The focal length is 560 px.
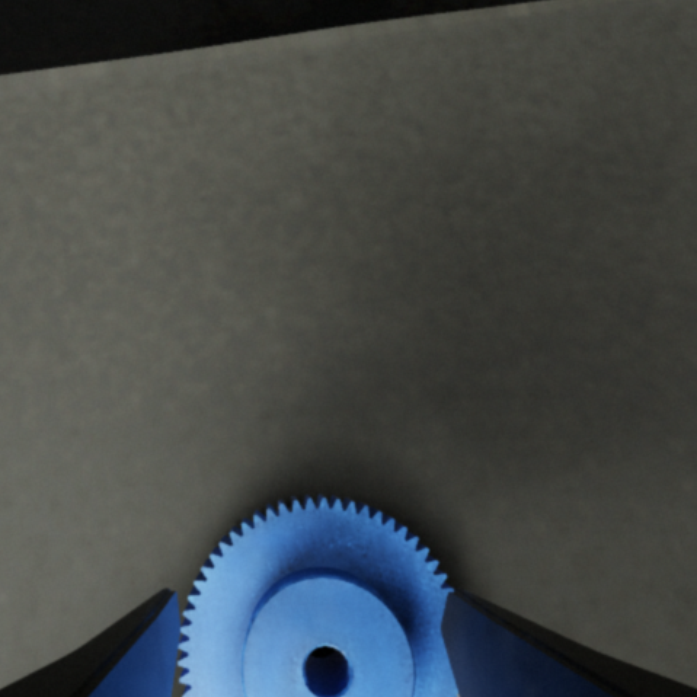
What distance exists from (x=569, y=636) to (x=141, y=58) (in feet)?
0.624

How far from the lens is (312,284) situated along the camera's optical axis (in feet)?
0.496

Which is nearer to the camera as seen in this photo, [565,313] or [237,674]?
[237,674]

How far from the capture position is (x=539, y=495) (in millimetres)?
149

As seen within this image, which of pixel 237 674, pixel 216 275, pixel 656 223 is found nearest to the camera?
pixel 237 674

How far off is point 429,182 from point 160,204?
7.7cm

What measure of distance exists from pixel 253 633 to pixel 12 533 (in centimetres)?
6.5

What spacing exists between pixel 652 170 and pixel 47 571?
7.61 inches

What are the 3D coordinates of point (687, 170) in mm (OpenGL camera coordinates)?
(95, 52, -173)

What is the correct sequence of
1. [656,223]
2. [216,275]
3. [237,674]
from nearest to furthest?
[237,674] → [216,275] → [656,223]

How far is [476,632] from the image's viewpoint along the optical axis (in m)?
0.098

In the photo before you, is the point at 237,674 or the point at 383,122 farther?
the point at 383,122

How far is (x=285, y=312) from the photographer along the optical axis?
14.9 centimetres

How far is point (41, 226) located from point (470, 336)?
0.121 m

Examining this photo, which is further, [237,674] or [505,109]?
[505,109]

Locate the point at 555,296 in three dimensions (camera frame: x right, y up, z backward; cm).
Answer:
(5.4, 1.5, -16.0)

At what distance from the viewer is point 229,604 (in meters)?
0.124

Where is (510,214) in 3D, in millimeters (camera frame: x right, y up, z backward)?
(44, 38, -163)

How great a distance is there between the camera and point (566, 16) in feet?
0.584

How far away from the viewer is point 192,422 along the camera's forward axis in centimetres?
14.0

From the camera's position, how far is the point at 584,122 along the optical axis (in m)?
0.171

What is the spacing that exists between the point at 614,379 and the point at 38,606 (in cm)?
15.3

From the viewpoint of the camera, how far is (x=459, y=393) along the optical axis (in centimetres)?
15.1
